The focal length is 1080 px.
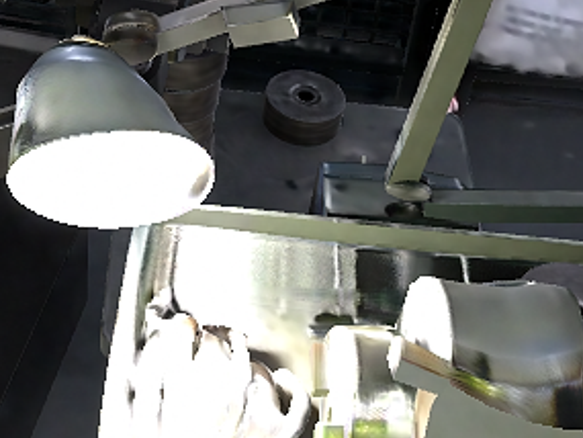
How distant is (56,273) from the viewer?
1518 millimetres

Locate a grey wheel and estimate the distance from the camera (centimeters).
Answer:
(318, 103), 131.9 centimeters

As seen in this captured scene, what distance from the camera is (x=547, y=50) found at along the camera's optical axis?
7.378 ft

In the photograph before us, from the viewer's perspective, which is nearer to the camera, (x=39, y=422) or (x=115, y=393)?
(x=115, y=393)

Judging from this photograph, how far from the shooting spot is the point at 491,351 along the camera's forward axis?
567mm

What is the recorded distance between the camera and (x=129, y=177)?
63.6 cm

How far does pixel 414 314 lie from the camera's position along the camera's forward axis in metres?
0.661

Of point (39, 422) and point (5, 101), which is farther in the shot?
point (39, 422)

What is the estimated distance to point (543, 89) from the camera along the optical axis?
2.446 meters

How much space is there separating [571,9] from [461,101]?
0.287m

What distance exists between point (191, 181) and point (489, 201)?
299 millimetres

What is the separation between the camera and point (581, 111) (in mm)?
2409

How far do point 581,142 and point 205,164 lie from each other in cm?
180.9

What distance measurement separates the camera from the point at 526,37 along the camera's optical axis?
2.231 m

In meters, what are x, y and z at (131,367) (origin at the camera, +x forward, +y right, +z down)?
(0.786, -0.116, 0.108)

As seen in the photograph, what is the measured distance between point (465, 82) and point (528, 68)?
5.25 inches

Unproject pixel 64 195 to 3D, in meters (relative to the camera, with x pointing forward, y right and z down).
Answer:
(0.690, -0.143, -0.014)
